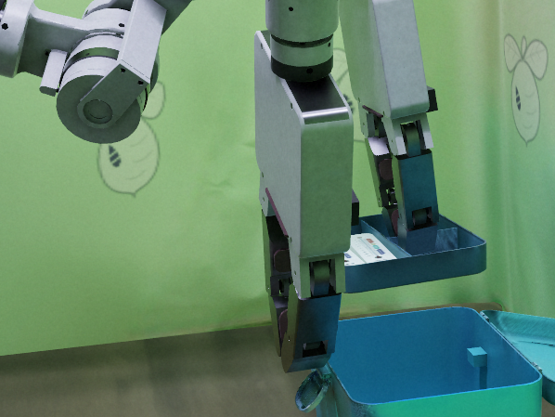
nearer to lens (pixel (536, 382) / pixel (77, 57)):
pixel (536, 382)
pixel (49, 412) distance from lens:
162 centimeters
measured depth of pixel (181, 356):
177 centimeters
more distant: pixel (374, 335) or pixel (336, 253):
pixel (374, 335)
